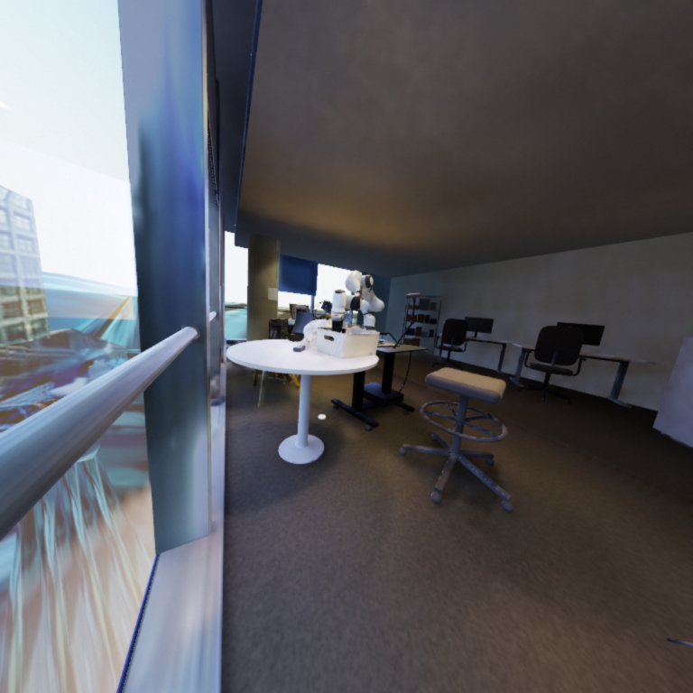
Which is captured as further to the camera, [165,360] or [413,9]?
[413,9]

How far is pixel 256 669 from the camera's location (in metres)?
0.59

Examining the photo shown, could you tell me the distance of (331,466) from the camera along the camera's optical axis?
1403 mm

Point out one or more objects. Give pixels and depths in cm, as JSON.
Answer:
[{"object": "white basket", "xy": [353, 343], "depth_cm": 130.6}]

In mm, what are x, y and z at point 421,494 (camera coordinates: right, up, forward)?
(450, -886, 1236)

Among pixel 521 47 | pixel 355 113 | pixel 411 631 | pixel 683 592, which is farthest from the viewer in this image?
pixel 355 113

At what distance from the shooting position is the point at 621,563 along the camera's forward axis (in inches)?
37.73

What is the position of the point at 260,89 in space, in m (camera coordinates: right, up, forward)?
(-0.625, 1.862, 1.502)

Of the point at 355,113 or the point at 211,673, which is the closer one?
the point at 211,673

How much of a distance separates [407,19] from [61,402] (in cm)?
205.6

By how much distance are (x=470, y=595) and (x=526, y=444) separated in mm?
1593

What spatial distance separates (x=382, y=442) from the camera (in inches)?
67.57

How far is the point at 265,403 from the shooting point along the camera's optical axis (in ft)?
7.27

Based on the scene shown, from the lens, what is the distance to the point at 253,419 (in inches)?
74.60

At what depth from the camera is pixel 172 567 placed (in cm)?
78.6

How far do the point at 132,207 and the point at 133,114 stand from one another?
24.9cm

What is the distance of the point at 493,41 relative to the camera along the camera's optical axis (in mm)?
1140

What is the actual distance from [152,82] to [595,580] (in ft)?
7.88
